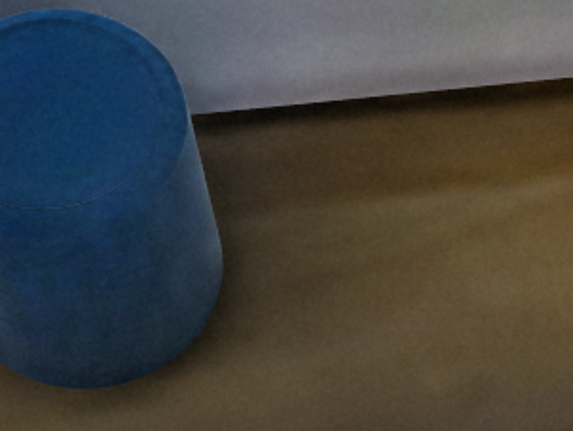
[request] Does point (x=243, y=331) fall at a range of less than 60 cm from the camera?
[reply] Yes
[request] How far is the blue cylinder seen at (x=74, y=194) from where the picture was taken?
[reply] Roughly 25.7 cm
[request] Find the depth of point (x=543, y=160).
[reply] Roughly 36.4 cm
